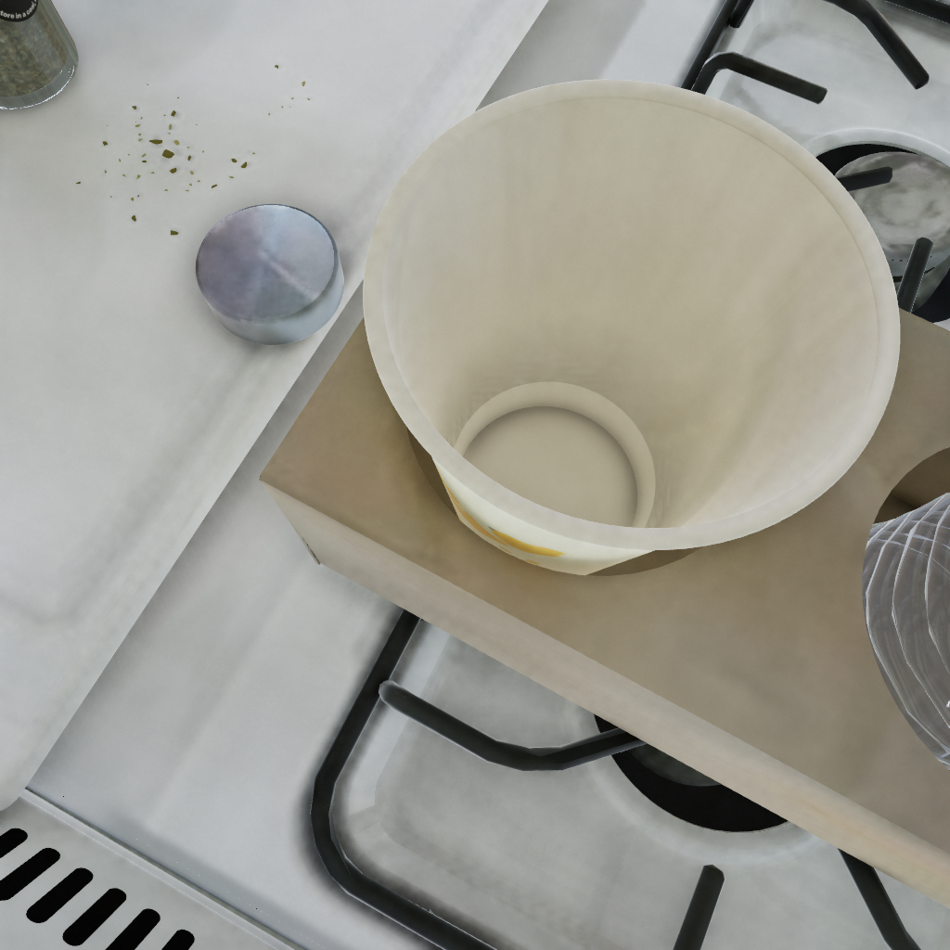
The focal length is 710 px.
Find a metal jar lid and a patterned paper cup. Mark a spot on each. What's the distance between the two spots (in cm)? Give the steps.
Metal jar lid: at (283, 272), depth ≈ 22.3 cm
Patterned paper cup: at (546, 288), depth ≈ 18.0 cm
Difference in the image plane ≈ 8.0 cm
Depth difference = 22.3 - 18.0 = 4.3 cm
Distance = √(difference in the image plane² + depth difference²) = √(8.0² + 4.3²) = 9.1 cm
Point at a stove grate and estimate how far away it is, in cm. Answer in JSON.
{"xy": [394, 699], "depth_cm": 21.3}
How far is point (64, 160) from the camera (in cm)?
25.2
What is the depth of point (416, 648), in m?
0.253
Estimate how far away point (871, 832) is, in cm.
15.5
